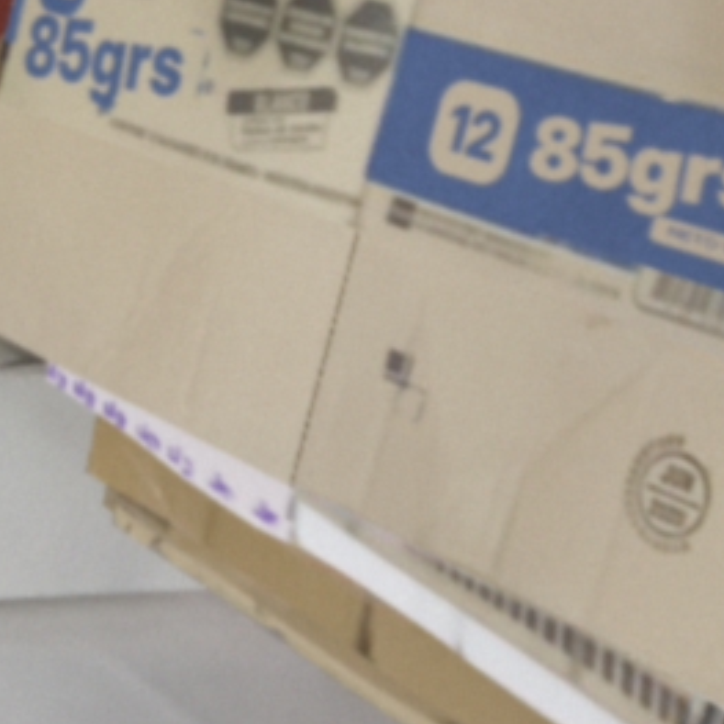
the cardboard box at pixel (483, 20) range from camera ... 68.1 cm
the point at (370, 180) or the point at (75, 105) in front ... the point at (370, 180)
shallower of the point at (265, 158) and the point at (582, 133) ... the point at (582, 133)
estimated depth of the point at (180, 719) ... 105.8 cm
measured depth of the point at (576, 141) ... 65.1 cm
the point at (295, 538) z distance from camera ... 78.5 cm
